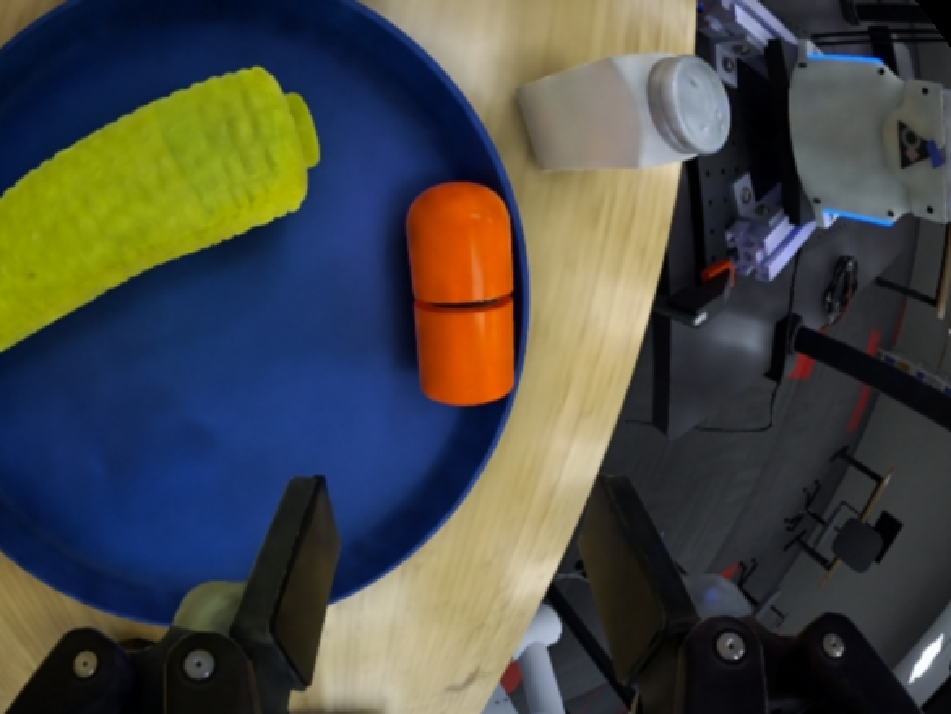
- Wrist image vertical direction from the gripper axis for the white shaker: up
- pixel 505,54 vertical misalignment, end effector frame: up: 12 cm
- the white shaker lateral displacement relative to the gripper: right: 5 cm
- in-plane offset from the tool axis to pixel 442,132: left: 0 cm, up: 8 cm
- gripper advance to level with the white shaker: 5 cm
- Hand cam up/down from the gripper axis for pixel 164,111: up
